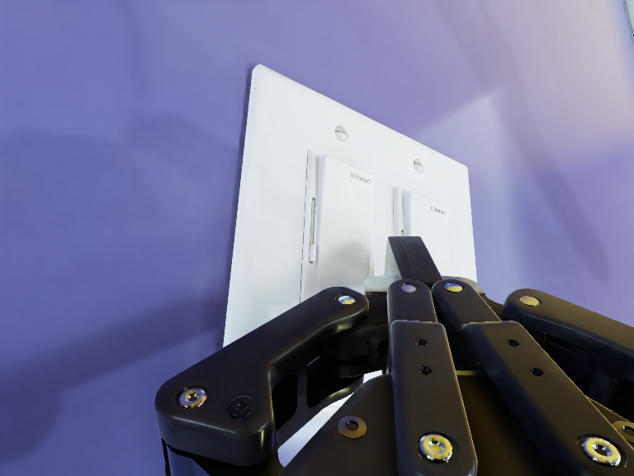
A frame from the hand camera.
Query: the light switch at pixel (344, 194) vs pixel (82, 351), which is further away
Result: the light switch at pixel (344, 194)
Query: How much depth separates pixel (191, 263) from pixel (275, 2)? No need to be exact. Don't use digits.
Result: five centimetres
Query: Tell me if pixel (621, 468) is beyond 10 centimetres from the camera. (yes/no)
Result: no
Query: Can you tell how much farther the camera is from pixel (126, 11) than from pixel (166, 383)? No need to be exact. Don't use digits.
Result: six centimetres
